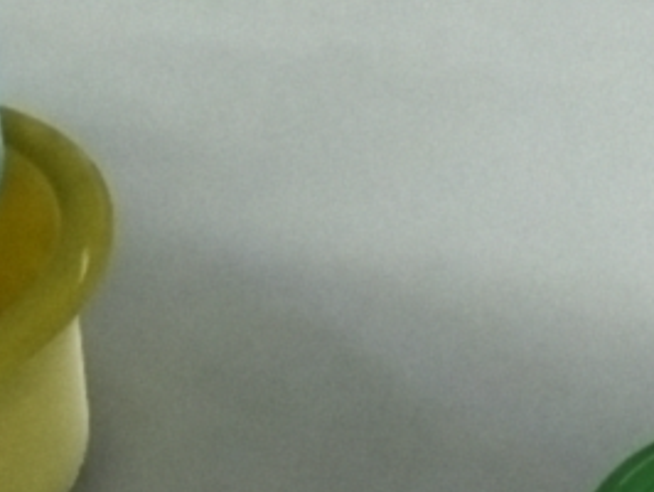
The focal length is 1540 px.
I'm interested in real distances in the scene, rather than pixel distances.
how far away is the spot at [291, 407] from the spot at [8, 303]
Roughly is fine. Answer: In the real scene, the spot at [8, 303] and the spot at [291, 407] are separated by 5 centimetres, point to point.
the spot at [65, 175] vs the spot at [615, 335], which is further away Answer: Comparing the spot at [615, 335] and the spot at [65, 175], the more distant object is the spot at [615, 335].
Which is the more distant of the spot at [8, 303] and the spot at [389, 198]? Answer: Between the spot at [389, 198] and the spot at [8, 303], the one that lies farther from the camera is the spot at [389, 198].
